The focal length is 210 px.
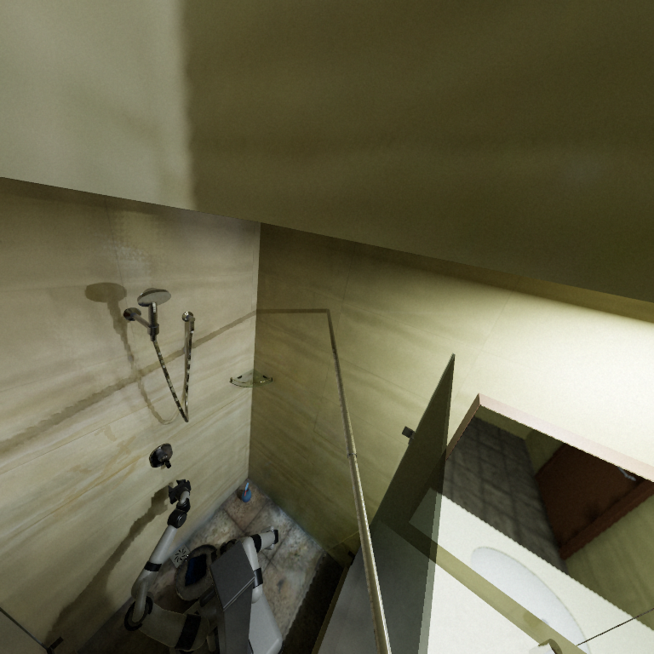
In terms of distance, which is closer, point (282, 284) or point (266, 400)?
point (282, 284)

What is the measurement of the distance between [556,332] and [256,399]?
1715 mm

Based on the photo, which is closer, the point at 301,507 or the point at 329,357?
the point at 329,357

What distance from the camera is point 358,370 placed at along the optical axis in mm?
1119

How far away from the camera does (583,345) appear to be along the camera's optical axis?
664mm

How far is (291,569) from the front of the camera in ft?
5.27

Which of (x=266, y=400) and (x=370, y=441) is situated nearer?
(x=370, y=441)

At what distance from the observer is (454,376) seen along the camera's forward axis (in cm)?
88.3

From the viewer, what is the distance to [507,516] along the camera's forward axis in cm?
83.5

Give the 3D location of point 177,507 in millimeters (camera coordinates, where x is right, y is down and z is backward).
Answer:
(-763, 923, -1097)

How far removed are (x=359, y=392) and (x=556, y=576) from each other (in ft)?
3.14

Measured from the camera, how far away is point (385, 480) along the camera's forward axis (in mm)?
1216

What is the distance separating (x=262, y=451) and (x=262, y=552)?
0.70 m

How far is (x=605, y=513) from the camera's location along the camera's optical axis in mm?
675

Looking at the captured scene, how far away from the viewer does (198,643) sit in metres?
0.89

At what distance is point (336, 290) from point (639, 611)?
1509mm

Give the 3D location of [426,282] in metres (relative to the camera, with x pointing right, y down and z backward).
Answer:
(0.391, -0.176, -0.847)
